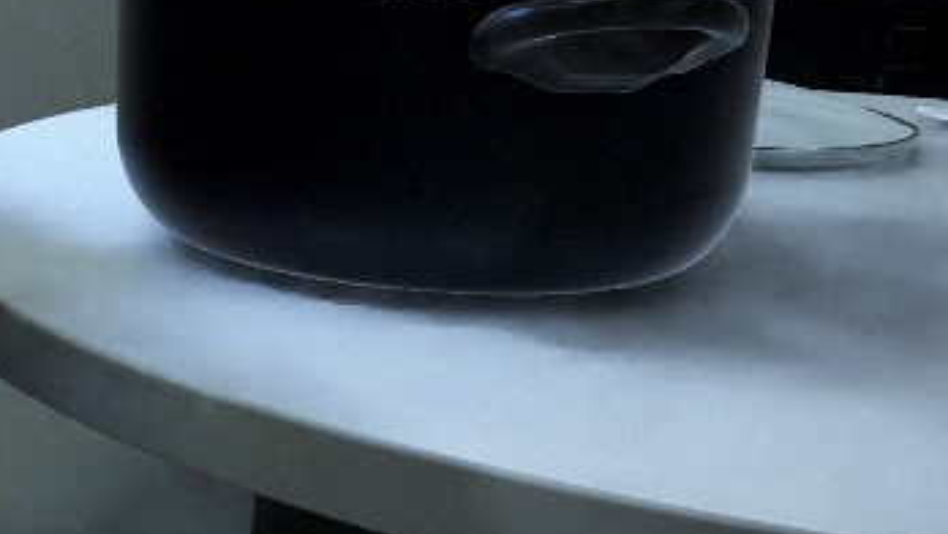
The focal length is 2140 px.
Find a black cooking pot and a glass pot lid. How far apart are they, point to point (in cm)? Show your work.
Black cooking pot: pixel (641, 123), depth ≈ 70.6 cm
Glass pot lid: pixel (859, 137), depth ≈ 105.4 cm
Difference in the image plane ≈ 17.7 cm
Depth difference = 105.4 - 70.6 = 34.8 cm
Distance = sqrt(difference in the image plane^2 + depth difference^2) = sqrt(17.7^2 + 34.8^2) = 39.0 cm
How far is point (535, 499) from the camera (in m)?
0.544
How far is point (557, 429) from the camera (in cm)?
58.7
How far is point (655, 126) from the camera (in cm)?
71.0
